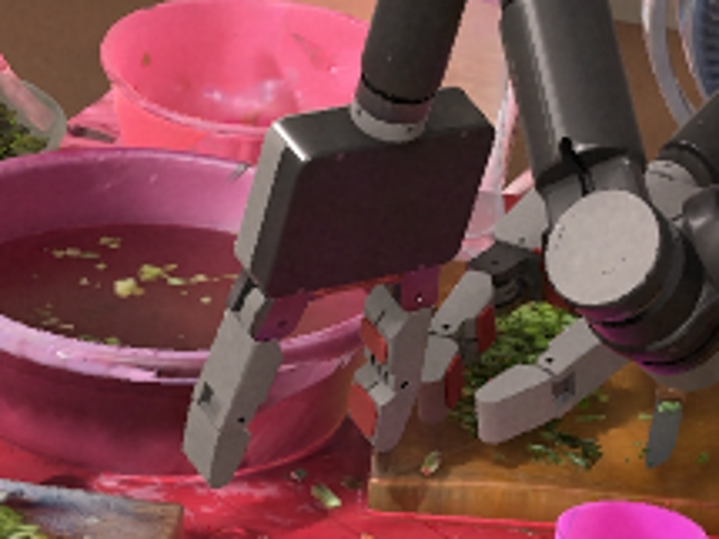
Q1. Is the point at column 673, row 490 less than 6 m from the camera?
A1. Yes

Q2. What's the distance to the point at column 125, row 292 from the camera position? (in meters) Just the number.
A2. 3.36

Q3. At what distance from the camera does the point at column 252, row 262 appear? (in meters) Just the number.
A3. 2.96

